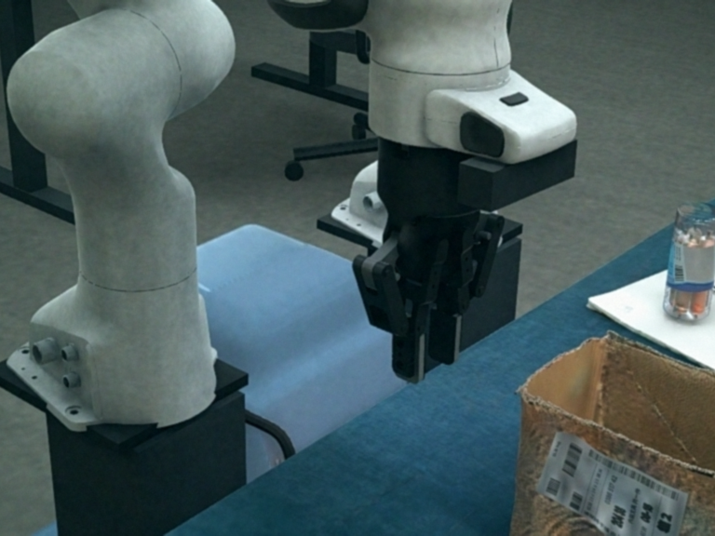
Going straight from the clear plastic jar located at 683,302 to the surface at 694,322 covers 0.034 m.
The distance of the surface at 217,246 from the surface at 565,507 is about 0.648 m.
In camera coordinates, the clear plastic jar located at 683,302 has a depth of 1.449 m.
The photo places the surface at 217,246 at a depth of 1.565 m.
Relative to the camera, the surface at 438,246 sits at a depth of 0.846 m.
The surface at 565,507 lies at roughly 1.054 m from the camera.
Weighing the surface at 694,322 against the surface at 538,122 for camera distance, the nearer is the surface at 538,122.
